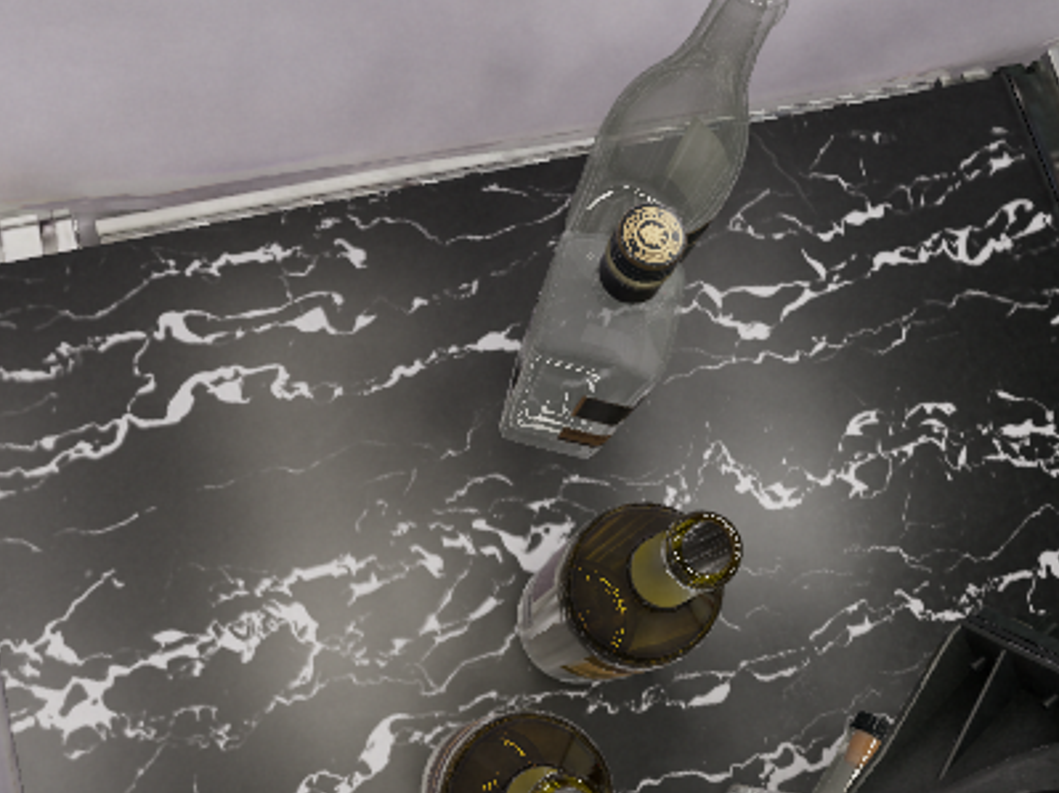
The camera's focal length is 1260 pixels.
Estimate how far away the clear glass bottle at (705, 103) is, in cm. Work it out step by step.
Actual size ≈ 6.4 cm
Opposite edges: (634, 78), (748, 119)
Size in the image = sqrt((748 - 634)^2 + (119 - 78)^2) = 121 px
Distance = focal length * actual size / size in the image = 1260 * 6.4 / 121 = 66.6 cm
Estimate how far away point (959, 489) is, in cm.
80.8
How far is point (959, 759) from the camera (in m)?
0.43
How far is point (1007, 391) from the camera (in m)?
0.84
